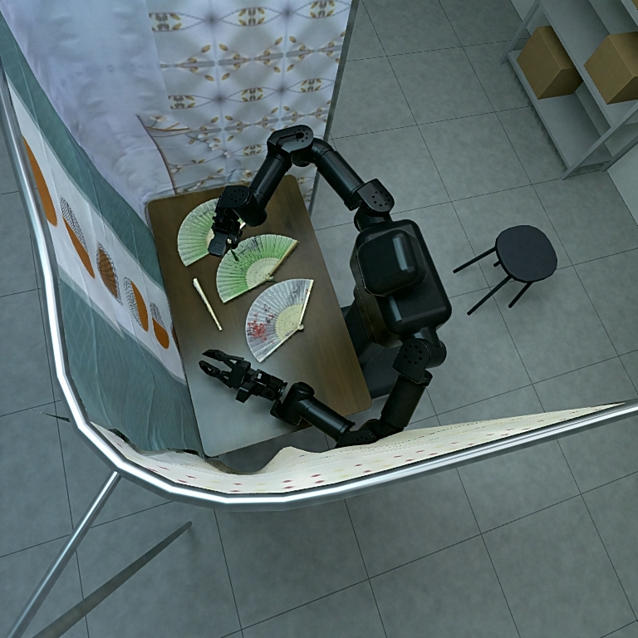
> How far into the scene is the white folding fan at column 267, row 331, counting from the camera? Tell me briefly.
5.3ft from the camera.
> which one closer to camera, the surface at column 220, row 327 or the surface at column 511, row 367? Reply in plain English.
The surface at column 220, row 327, by the look of it.
> Where along the depth axis is the green folding fan at column 266, row 260, counting from the camera? Answer in a sentence.
It's roughly 5.6ft from the lens.
> How far is the surface at column 112, row 156 from where the picture was taken? Tell me briefly.
Around 4.9ft.
> Range to the surface at column 58, row 565? Answer in a sentence.
Its depth is about 1.7ft.
> How far away does the surface at column 290, row 31 sit from the point where this was shot? Tell me briefly.
Roughly 4.2ft from the viewpoint.
> What's the straight distance from the white folding fan at column 267, row 331 over to the surface at column 511, row 367? Answer in a sentence.
It comes to 5.2ft.
